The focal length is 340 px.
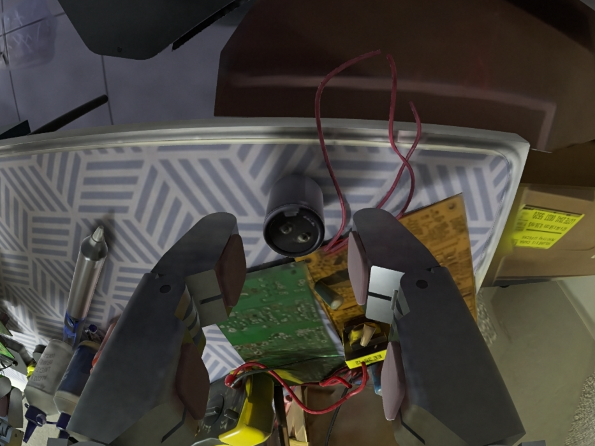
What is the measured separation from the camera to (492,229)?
0.226 metres

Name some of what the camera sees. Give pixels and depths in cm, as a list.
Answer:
- thin red strand (374, 54): 14.1 cm
- large black capacitor (296, 223): 17.9 cm

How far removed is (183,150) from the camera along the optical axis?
0.199 m

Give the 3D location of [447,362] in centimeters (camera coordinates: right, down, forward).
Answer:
(4.6, 4.4, 9.2)

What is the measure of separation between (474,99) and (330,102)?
149mm

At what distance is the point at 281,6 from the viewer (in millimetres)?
288

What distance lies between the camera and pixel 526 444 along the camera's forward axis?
64 mm

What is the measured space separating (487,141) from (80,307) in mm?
351

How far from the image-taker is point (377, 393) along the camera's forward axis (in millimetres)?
271

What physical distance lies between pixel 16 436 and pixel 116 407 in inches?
14.95

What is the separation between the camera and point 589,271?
1.525 feet

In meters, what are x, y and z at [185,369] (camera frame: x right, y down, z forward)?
(-0.037, 0.048, 0.100)

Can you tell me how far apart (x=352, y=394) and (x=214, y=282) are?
17.6cm

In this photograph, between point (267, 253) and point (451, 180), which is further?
point (267, 253)

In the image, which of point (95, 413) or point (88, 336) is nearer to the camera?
point (95, 413)

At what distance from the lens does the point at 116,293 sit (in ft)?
0.901

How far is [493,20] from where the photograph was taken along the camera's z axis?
276 millimetres
